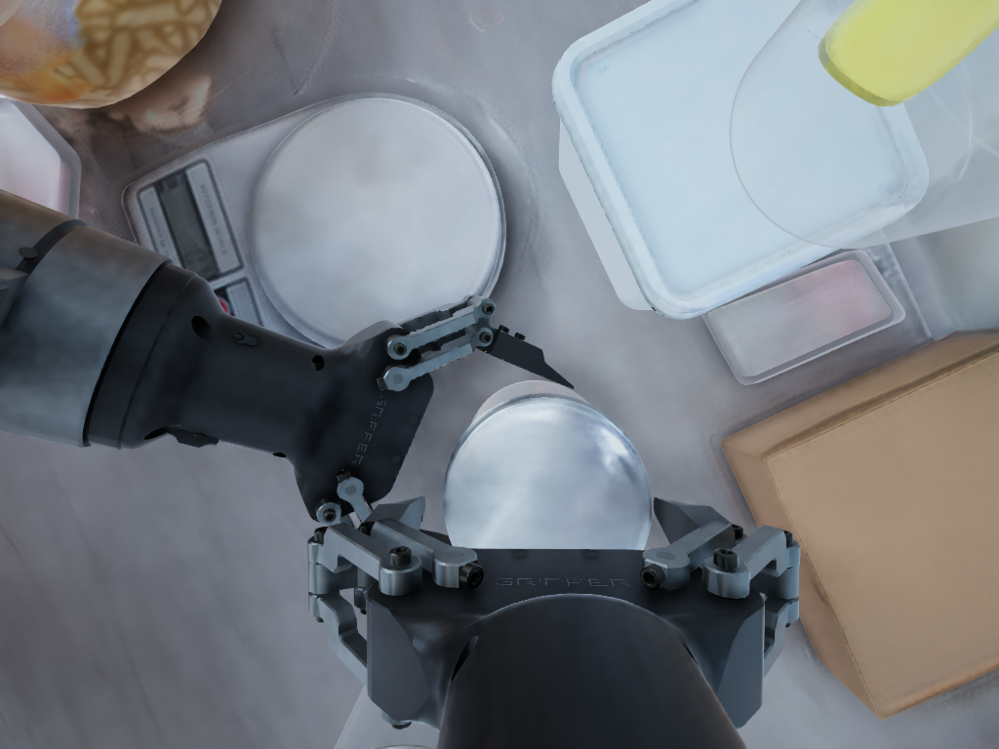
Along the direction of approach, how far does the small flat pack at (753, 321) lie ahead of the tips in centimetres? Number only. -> 5.7
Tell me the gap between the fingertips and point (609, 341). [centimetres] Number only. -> 11.9
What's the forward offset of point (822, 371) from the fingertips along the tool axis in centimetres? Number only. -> 7.6
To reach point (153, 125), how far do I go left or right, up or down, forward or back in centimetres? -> left 24.0, up 21.5, forward 7.6
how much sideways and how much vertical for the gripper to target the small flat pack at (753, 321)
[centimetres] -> right 13.1, up 8.8
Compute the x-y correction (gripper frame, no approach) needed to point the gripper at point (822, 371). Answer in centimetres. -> right 18.4, up 5.8
